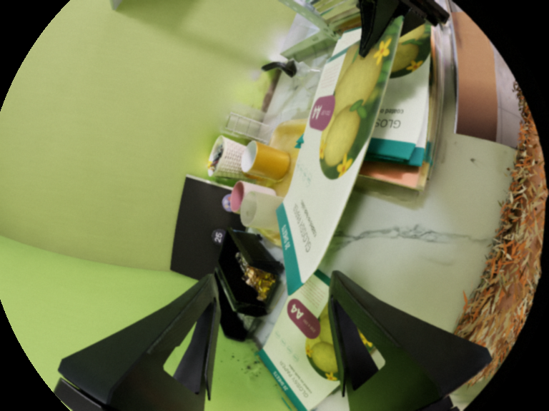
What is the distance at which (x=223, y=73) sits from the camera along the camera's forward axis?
56.8 cm

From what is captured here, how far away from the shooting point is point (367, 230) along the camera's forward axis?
303 millimetres

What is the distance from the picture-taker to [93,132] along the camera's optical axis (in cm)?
41.1

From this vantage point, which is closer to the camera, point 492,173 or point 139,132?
point 492,173

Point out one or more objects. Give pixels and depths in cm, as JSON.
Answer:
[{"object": "gold mug", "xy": [259, 161], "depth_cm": 46.1}, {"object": "clear acrylic stand", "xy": [259, 132], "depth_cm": 60.4}, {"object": "black organizer bin", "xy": [247, 243], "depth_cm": 51.1}, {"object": "photo paper pack", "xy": [324, 200], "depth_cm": 21.5}]

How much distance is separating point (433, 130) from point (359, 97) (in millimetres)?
128

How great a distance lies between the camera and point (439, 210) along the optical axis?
207mm

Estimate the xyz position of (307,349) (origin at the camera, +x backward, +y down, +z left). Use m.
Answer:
(-0.335, 0.300, -0.069)

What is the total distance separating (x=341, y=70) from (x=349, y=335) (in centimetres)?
28.7

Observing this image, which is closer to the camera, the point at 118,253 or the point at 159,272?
the point at 118,253

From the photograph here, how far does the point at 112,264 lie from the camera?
1.793 ft

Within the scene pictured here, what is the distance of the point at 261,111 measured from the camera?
684mm

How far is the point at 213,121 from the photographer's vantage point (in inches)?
24.04

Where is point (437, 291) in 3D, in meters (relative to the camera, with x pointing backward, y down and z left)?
(-0.186, 0.115, -0.217)

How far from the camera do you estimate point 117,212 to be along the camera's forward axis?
524 millimetres

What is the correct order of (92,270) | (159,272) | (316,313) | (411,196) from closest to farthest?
(411,196) < (316,313) < (92,270) < (159,272)

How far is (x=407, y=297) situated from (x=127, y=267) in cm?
82.8

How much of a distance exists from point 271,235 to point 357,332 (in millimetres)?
426
